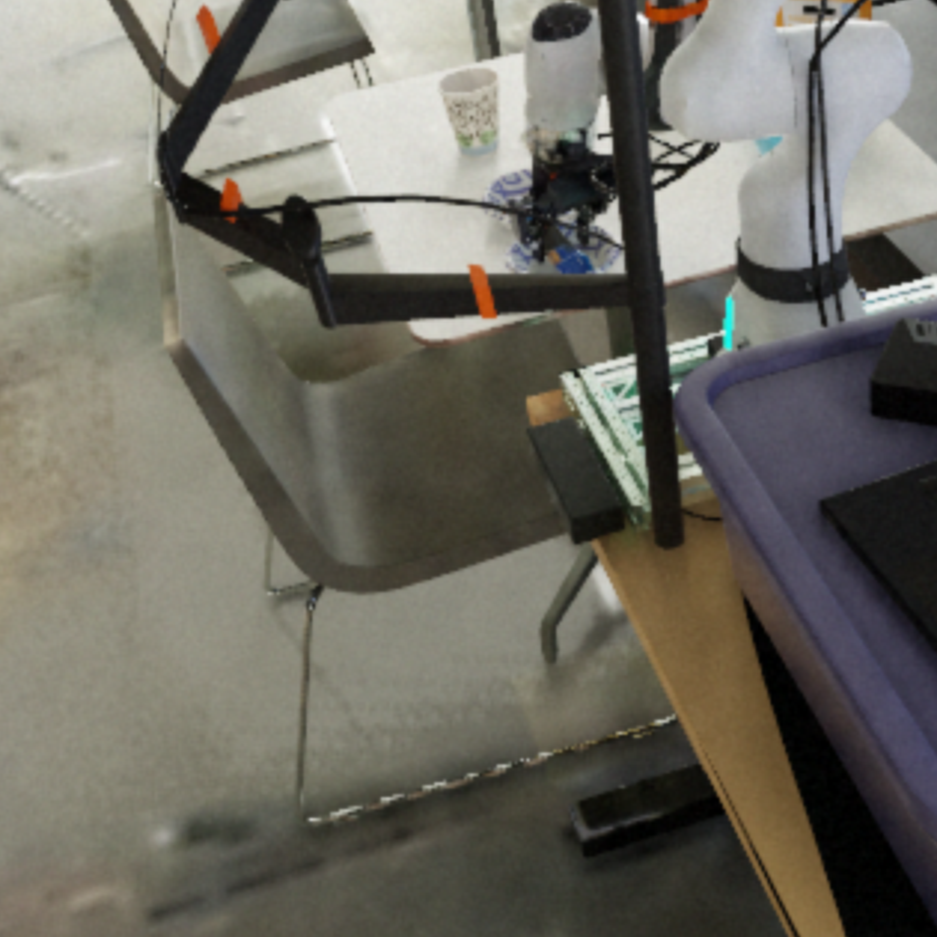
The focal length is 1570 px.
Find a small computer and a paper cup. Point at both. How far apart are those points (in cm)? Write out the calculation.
Small computer: at (917, 370), depth ≈ 140.2 cm
Paper cup: at (471, 129), depth ≈ 229.1 cm
Difference across the image ≈ 55.2 cm
Depth difference = 229.1 − 140.2 = 88.9 cm
Straight-line distance = √(difference across the image² + depth difference²) = √(55.2² + 88.9²) = 104.6 cm
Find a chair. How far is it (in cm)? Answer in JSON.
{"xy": [388, 483], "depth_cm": 224.5}
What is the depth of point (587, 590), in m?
2.621
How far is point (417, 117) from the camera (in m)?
2.464
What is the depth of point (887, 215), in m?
2.068
